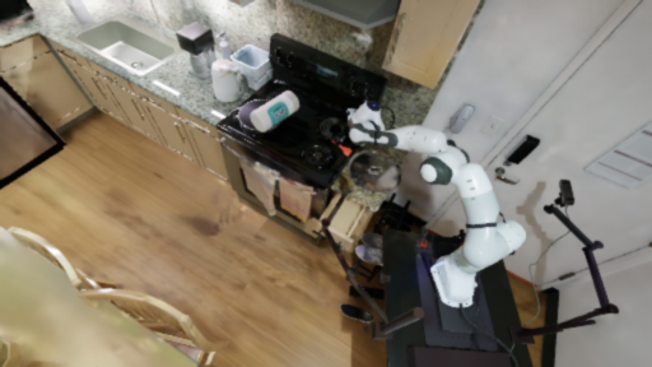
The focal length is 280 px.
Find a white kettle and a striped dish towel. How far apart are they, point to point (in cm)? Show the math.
White kettle: pixel (226, 69), depth ≈ 169.6 cm
Striped dish towel: pixel (262, 175), depth ≈ 157.8 cm
Gap across the image ≈ 68.1 cm
Depth gap = 169.6 − 157.8 = 11.8 cm
Total distance = √(gap across the image² + depth gap²) = √(68.1² + 11.8²) = 69.1 cm
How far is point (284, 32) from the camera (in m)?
1.733
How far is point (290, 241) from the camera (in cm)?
227.4
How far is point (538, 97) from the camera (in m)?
1.311
